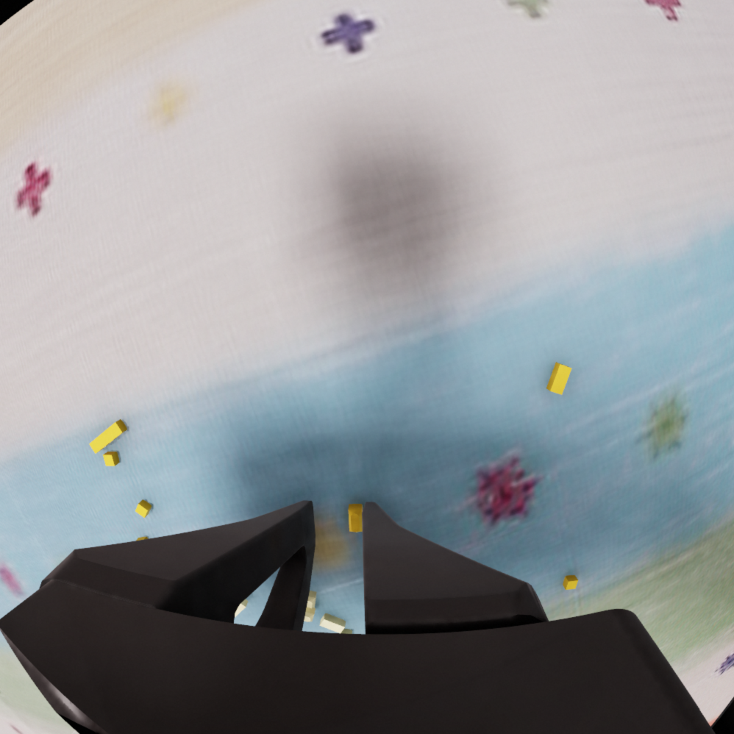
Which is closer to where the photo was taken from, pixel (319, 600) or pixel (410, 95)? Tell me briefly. Pixel (410, 95).
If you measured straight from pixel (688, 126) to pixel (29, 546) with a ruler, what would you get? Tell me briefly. Straight line: 309 mm.
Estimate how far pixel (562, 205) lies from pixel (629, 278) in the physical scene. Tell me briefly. Best guess: 30 mm.
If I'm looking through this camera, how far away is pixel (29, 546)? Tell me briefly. About 139 mm from the camera.
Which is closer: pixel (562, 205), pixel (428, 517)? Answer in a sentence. The closer one is pixel (562, 205).
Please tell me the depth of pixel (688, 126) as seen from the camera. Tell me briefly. 96 mm, roughly.
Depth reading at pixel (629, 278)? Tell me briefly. Approximately 108 mm.
